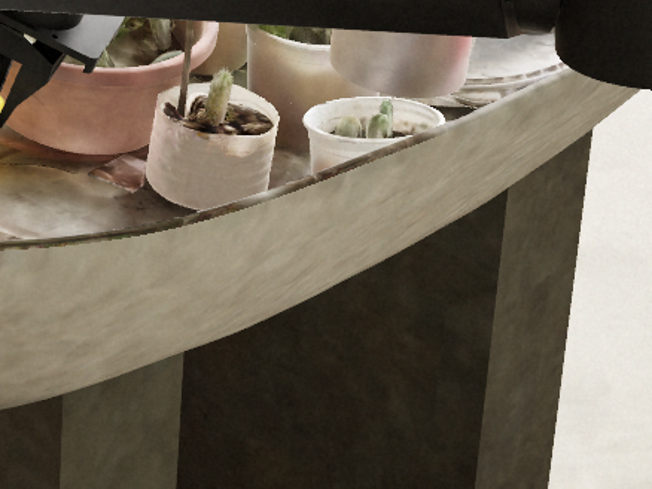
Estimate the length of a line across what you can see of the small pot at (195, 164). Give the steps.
True span ≈ 8.2 cm
Opposite edges: (153, 129), (273, 149)
Span in the image = √((273 - 153)² + (149 - 129)²) = 122 px
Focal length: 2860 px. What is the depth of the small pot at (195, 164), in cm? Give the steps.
Depth = focal length × true span / span in the image = 2860 × 8.2 / 122 = 192.2 cm
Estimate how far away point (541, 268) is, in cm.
224.0
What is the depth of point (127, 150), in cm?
199.5
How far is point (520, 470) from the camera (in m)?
2.329
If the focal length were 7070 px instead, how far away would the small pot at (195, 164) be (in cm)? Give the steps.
Depth = focal length × true span / span in the image = 7070 × 8.2 / 122 = 475.2 cm
